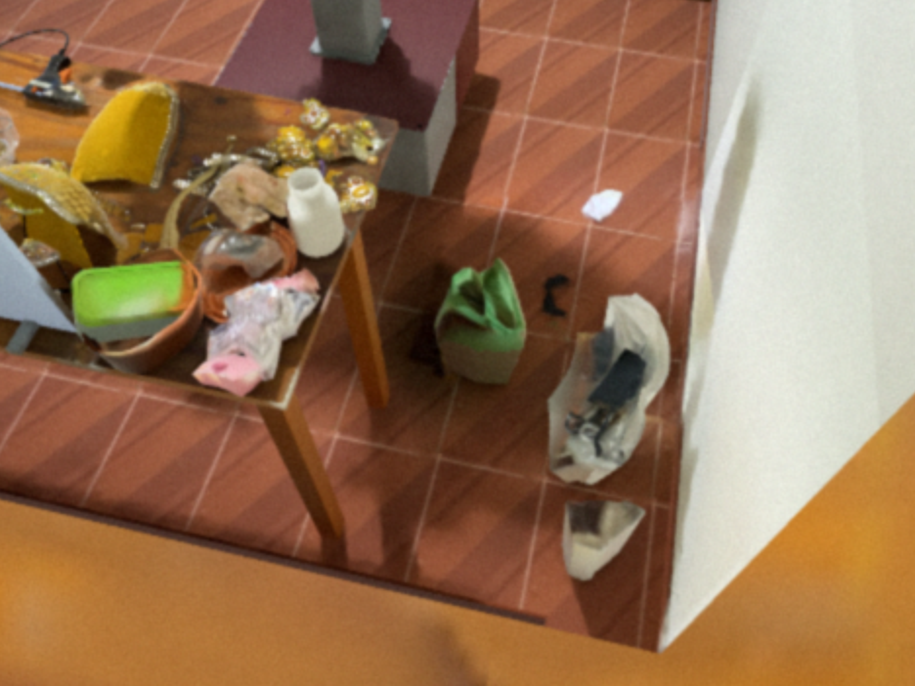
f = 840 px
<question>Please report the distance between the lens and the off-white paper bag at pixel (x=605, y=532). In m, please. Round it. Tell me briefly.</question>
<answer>That's 1.6m.</answer>
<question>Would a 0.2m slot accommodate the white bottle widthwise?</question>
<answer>yes</answer>
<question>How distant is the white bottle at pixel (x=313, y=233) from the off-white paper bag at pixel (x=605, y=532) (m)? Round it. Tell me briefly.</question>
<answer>~0.8m</answer>
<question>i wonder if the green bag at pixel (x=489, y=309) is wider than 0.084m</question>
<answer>yes</answer>
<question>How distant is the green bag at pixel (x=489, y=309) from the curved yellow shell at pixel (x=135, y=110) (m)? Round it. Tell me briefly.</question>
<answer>Roughly 0.8m.</answer>
